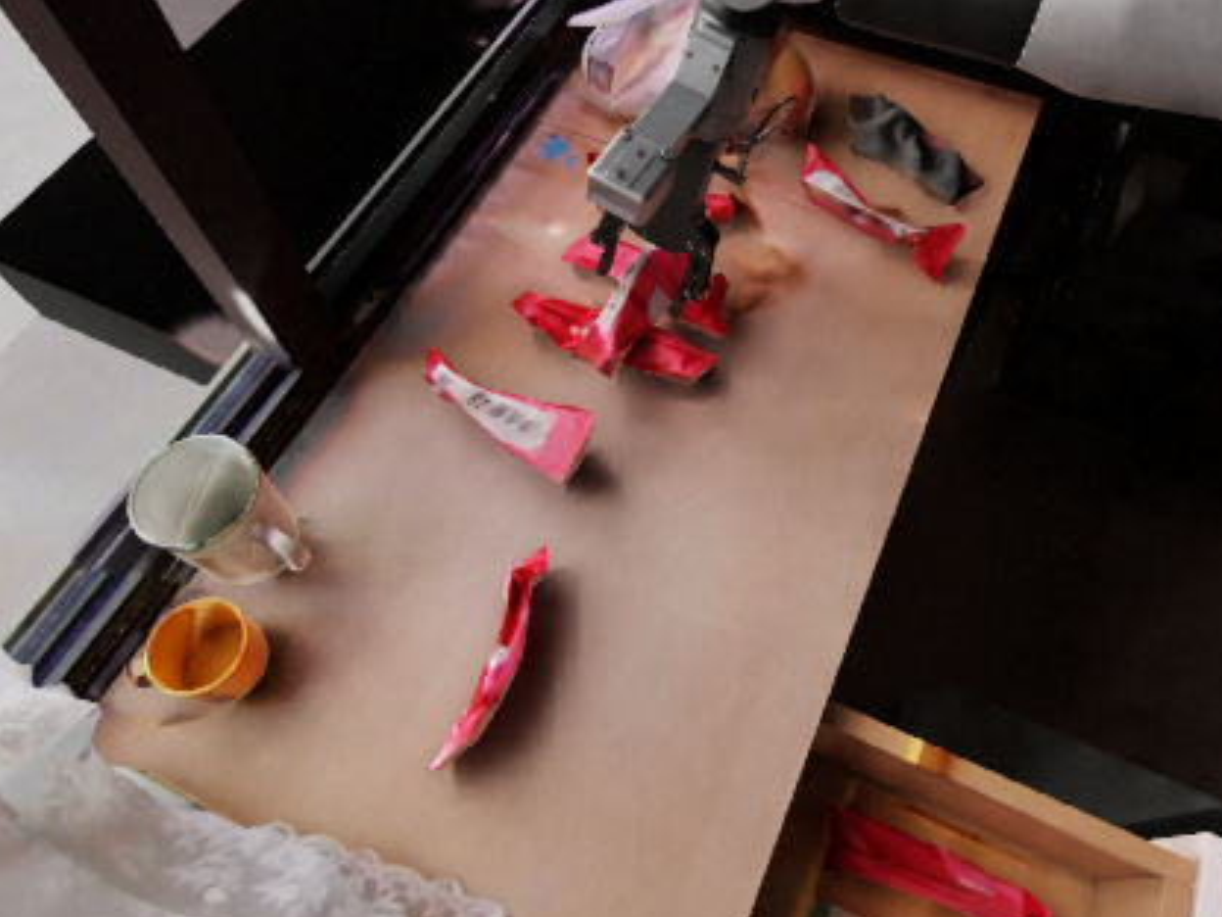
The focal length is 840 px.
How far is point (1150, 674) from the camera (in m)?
1.528
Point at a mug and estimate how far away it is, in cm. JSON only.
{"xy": [174, 501], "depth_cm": 60.7}
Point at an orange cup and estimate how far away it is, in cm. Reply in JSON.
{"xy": [230, 645], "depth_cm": 62.1}
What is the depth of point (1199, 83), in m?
0.466
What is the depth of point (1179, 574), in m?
1.616
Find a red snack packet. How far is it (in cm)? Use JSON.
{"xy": [909, 865], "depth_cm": 63.7}
